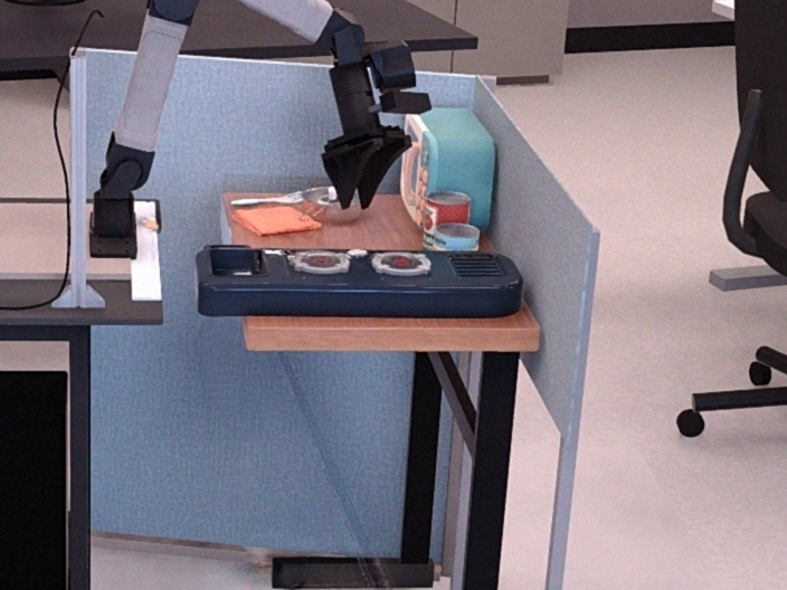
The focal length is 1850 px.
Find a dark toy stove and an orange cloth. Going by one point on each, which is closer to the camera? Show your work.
Dark toy stove: pixel (434, 294), depth ≈ 249.0 cm
Orange cloth: pixel (257, 220), depth ≈ 284.0 cm
Depths: 249.0 < 284.0
Closer to the camera: dark toy stove
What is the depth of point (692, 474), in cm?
374.0
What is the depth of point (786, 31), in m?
3.395
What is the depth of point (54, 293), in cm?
255.7
